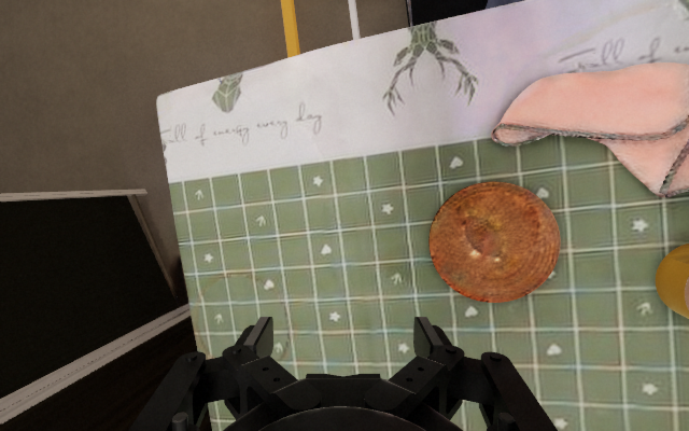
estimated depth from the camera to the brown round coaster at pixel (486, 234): 42 centimeters
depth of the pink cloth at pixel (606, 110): 37 centimeters
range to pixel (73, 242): 107 centimeters
